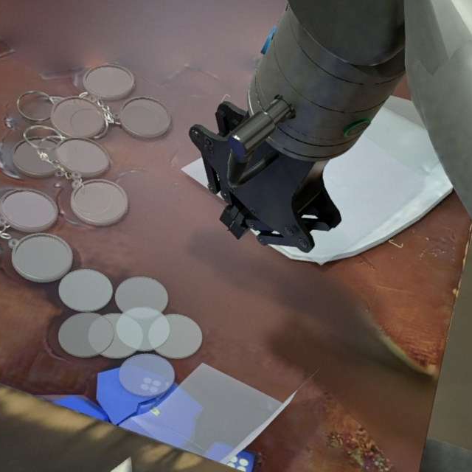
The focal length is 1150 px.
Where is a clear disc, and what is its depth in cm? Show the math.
Position in the image: (143, 323)
Opposite edges: (115, 328), (170, 328)
Apparent size = 170 - 115 = 55 px
Actual size ~ 3.7 cm
Depth = focal length * actual size / apparent size = 1150 * 3.7 / 55 = 77.4 cm
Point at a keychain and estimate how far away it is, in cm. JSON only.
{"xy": [71, 153], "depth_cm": 87.3}
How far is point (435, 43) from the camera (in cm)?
35.8
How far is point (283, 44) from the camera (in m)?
0.469
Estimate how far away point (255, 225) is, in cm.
62.7
